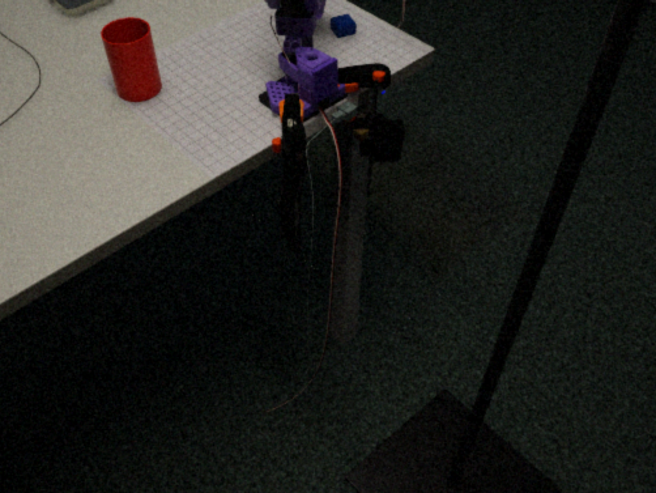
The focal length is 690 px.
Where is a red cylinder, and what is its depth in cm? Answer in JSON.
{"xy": [133, 47], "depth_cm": 92.0}
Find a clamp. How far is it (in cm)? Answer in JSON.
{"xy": [289, 204], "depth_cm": 90.8}
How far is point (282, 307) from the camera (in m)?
1.65
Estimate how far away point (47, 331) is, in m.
1.63
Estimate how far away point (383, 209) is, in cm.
184.6
